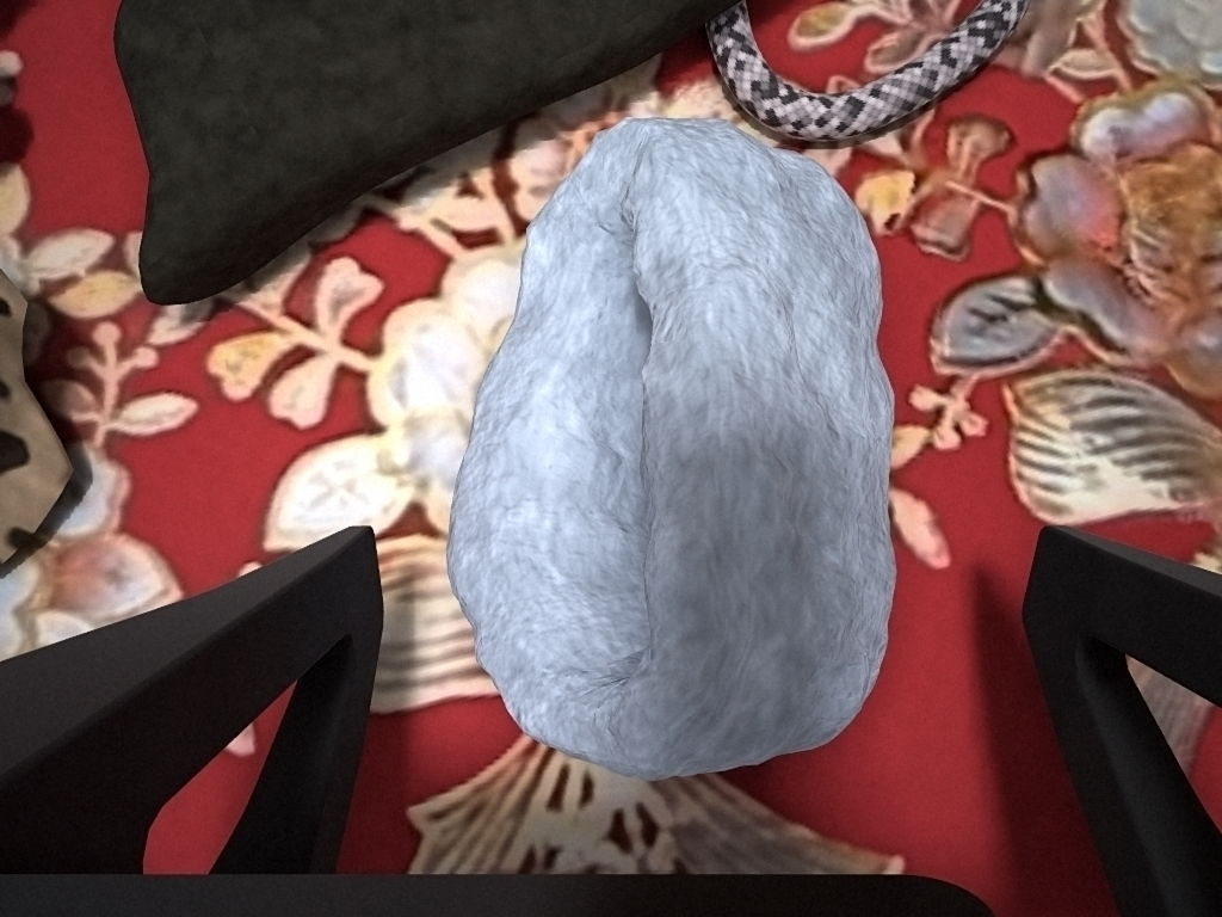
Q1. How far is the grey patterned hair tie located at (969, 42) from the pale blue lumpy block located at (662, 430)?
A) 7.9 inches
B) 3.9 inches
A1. B) 3.9 inches

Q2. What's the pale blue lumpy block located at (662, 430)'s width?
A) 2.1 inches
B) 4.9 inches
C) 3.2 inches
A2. A) 2.1 inches

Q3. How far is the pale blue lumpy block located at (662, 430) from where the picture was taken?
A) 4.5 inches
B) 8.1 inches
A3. A) 4.5 inches

